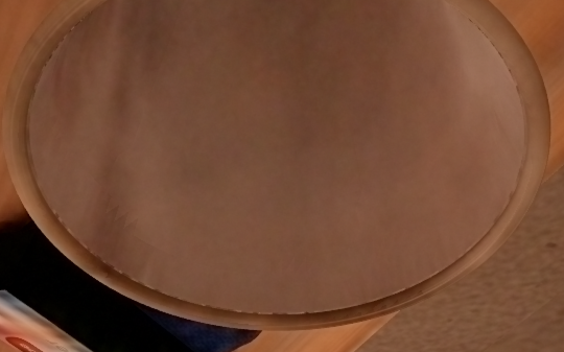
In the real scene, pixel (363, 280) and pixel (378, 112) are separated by 2 inches, point to point.
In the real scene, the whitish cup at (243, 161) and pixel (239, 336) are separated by 7 inches, point to point.
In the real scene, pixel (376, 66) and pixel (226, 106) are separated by 2 inches, point to point.
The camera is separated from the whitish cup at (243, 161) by 9 inches.
